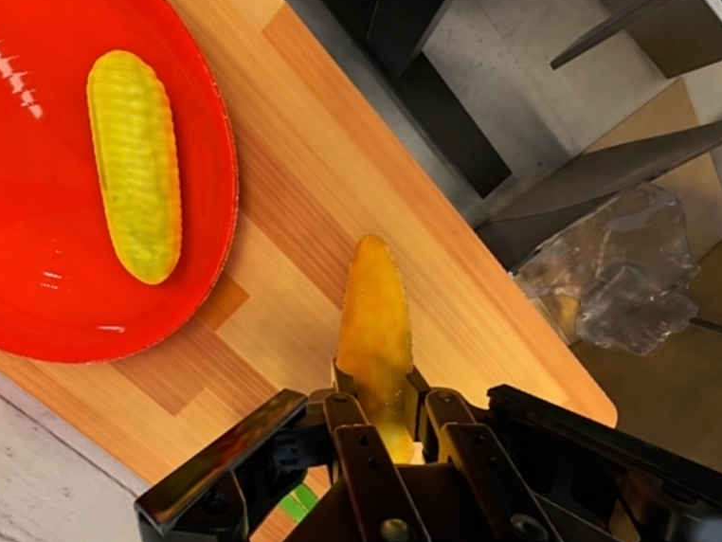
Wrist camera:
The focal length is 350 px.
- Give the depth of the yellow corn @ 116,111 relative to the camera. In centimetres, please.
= 13.2
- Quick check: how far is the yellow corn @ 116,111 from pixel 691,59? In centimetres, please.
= 89.4
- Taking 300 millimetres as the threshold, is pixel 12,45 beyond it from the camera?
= No
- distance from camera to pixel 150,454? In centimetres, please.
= 18.8
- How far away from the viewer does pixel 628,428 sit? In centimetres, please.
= 62.2
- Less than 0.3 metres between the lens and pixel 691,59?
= No
